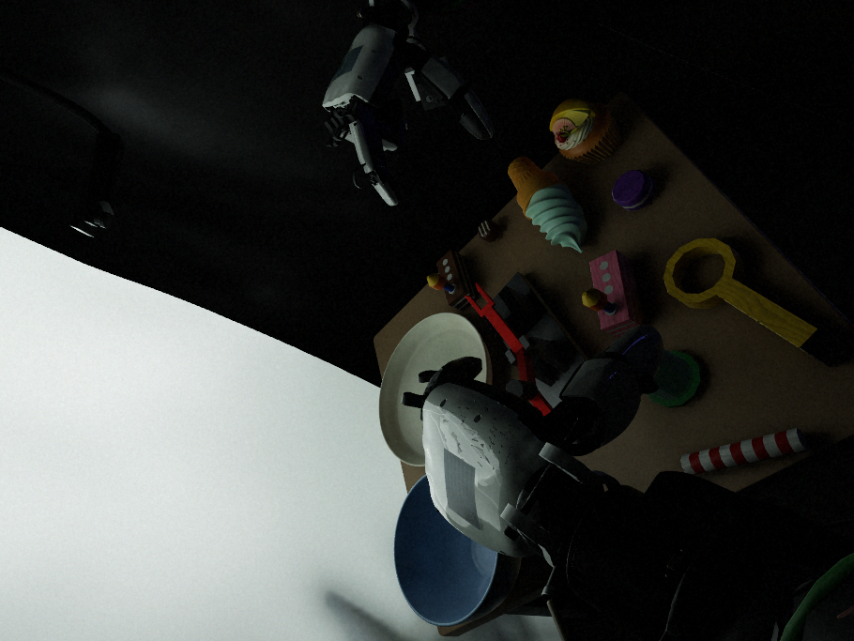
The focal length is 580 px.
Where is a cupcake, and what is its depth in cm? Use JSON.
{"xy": [597, 130], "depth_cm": 63.3}
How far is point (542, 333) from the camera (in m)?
0.637
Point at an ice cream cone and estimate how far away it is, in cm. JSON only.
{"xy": [559, 223], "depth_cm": 63.8}
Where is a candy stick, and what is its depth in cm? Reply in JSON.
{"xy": [795, 443], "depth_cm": 42.0}
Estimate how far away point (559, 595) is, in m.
0.268
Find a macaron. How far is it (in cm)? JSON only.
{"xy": [632, 184], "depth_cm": 59.6}
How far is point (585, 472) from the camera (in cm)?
27.3
